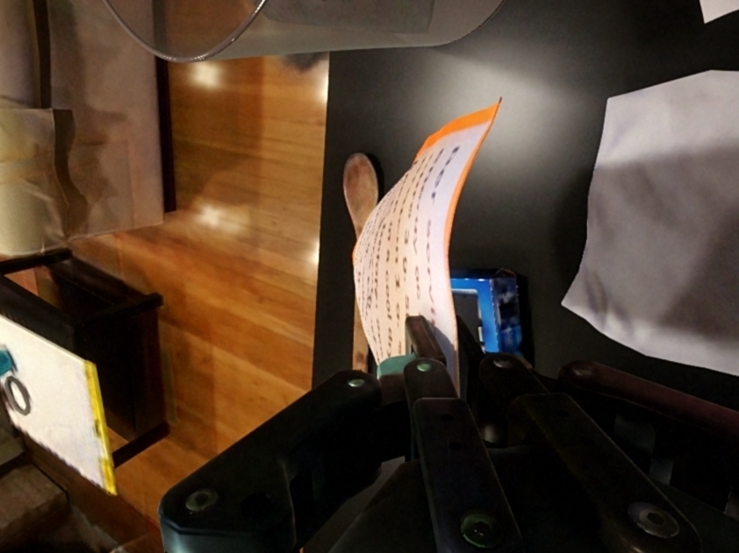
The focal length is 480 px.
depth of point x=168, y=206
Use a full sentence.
The distance from the camera to point x=168, y=206 is 190.9 cm.
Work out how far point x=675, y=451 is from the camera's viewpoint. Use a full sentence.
Measured from the camera, point x=675, y=451 is 10.5 cm away.
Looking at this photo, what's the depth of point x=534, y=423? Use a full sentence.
The depth of point x=534, y=423 is 9.7 cm.
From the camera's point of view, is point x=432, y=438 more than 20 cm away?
No
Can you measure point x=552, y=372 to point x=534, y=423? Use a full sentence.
Taking depth into account, point x=552, y=372 and point x=534, y=423 are 45.2 cm apart.
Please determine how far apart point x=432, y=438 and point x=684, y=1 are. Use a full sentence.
A straight line from point x=432, y=438 to point x=684, y=1 would be 44.1 cm long.
